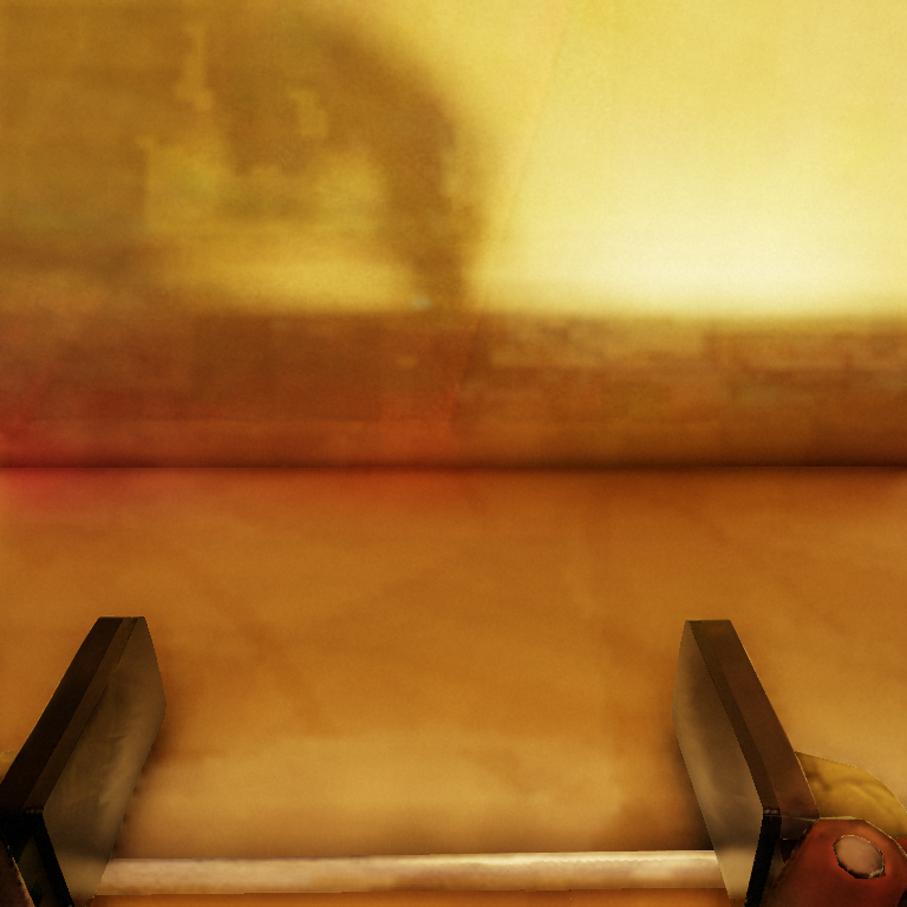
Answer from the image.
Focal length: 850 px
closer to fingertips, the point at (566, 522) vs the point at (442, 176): the point at (566, 522)
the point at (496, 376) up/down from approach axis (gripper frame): up by 12 millimeters
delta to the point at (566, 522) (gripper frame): right by 32 millimeters, down by 14 millimeters, forward by 49 millimeters
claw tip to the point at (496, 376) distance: 79 millimeters
